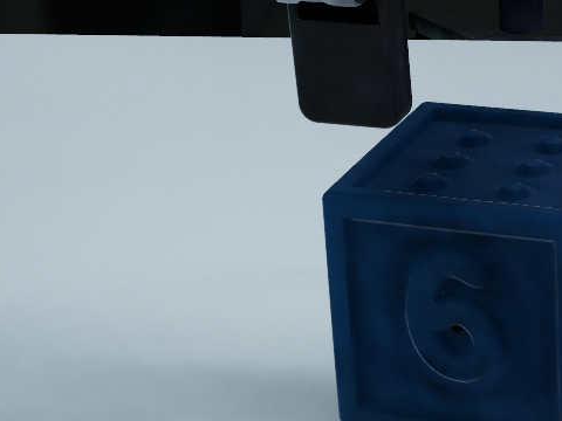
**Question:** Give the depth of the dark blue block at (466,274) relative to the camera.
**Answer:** 479 mm

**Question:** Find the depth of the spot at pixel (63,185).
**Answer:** 776 mm

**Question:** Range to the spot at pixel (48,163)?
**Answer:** 794 mm

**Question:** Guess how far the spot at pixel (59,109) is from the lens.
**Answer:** 839 mm

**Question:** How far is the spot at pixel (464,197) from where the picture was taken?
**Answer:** 483 mm

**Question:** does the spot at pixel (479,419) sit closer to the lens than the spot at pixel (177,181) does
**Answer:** Yes

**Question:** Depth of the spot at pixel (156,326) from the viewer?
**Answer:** 676 mm

